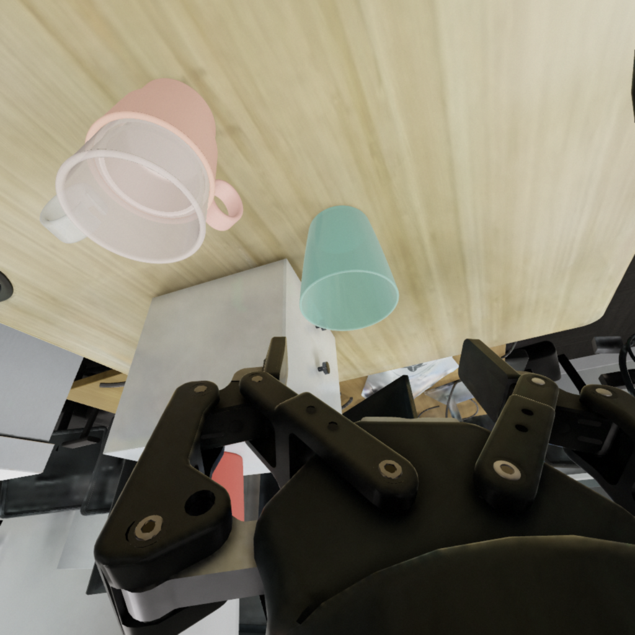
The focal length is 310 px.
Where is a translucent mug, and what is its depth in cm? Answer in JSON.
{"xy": [165, 185], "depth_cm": 19.7}
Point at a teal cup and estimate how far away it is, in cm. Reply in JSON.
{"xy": [364, 284], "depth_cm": 28.1}
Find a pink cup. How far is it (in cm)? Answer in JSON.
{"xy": [187, 108], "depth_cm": 16.6}
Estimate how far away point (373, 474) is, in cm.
6.8
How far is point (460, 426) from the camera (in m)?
0.092
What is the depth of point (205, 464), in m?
0.103
